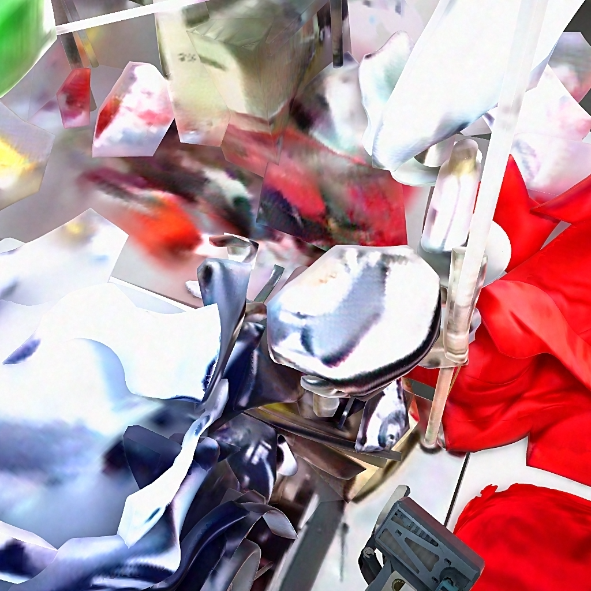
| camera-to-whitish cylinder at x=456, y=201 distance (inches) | 20.5 |
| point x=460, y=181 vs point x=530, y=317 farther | point x=530, y=317 |
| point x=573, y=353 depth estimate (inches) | 25.1 |
